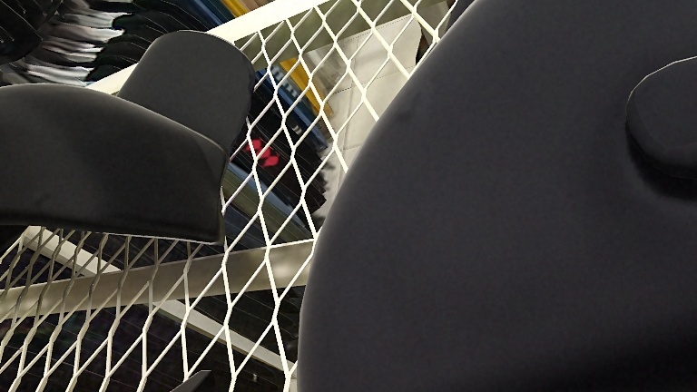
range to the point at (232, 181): 126.2cm
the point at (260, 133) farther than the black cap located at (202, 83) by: 108.6cm
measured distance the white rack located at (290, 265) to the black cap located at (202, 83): 13.3cm
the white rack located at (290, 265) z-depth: 26.4cm
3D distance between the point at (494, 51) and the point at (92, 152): 18.6cm
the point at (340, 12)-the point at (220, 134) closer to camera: the point at (220, 134)
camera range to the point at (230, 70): 30.2cm
